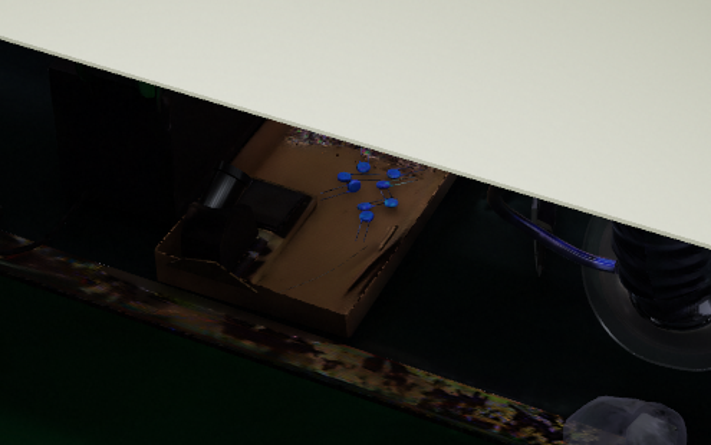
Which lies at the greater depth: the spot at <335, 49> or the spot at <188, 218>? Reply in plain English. Given the spot at <335, 49> and the spot at <188, 218>, the farther one from the lens is the spot at <188, 218>.
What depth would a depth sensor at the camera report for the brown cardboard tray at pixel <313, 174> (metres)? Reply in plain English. The brown cardboard tray at pixel <313, 174> appears at a camera distance of 1.74 m.
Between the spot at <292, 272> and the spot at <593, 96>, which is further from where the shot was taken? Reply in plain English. When the spot at <593, 96> and the spot at <292, 272> are compared by camera distance, the farther is the spot at <292, 272>.
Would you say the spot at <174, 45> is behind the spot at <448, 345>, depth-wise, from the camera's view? No.
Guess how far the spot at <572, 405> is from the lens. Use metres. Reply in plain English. Along the camera's viewing axis, the spot at <572, 405> is 1.52 m out.
